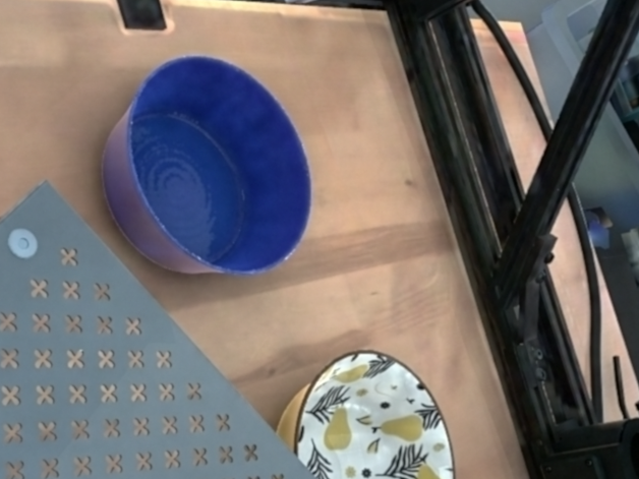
Let me check the distance from the grey perforated shelf riser at (44, 216) to the blue bowl at (205, 204). I need it in centimeters.
Answer:
Roughly 22.6 centimeters
Compute the depth of the spot at (252, 434) in camera coordinates. I need it in centimeters.
Answer:
Roughly 34.5 centimeters
quick check: the grey perforated shelf riser at (44, 216) or the blue bowl at (205, 204) closer to cam?
Answer:
The grey perforated shelf riser
How far is the spot at (400, 130) from me, looking through this camera? I need it in centimeters.
Answer:
Roughly 68.2 centimeters
